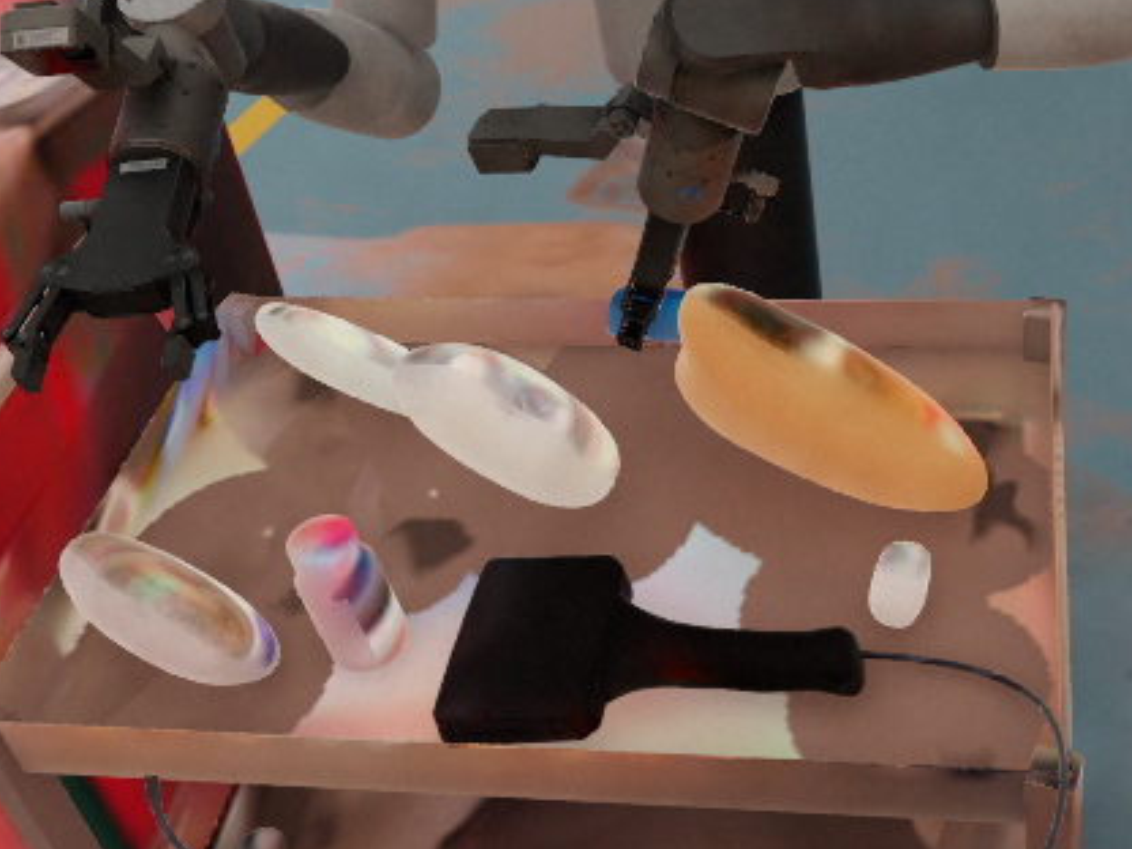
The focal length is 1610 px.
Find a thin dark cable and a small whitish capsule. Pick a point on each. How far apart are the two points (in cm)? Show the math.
Thin dark cable: at (153, 790), depth ≈ 79.6 cm
Small whitish capsule: at (893, 567), depth ≈ 95.8 cm
Gap across the image ≈ 38.8 cm
Depth gap = 95.8 - 79.6 = 16.2 cm
Total distance = sqrt(gap across the image^2 + depth gap^2) = sqrt(38.8^2 + 16.2^2) = 42.0 cm
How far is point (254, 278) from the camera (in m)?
1.375
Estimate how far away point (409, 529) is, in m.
1.084
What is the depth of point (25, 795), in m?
0.957
